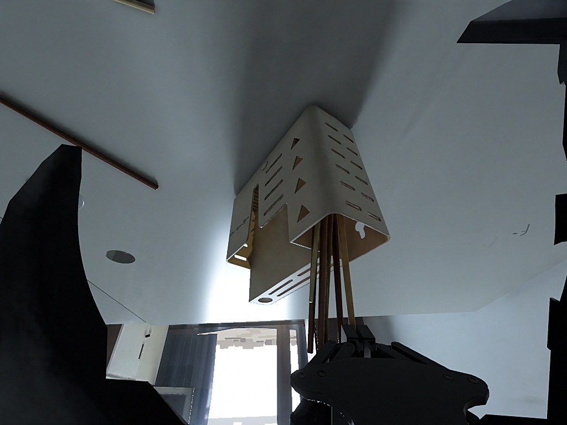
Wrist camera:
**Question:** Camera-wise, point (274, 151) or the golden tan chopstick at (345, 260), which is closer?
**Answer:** That's the golden tan chopstick at (345, 260).

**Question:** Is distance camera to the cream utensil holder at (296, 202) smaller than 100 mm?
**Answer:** nope

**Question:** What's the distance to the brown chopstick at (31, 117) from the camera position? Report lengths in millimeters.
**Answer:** The depth is 295 mm.

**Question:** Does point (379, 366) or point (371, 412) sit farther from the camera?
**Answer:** Point (379, 366) is further.

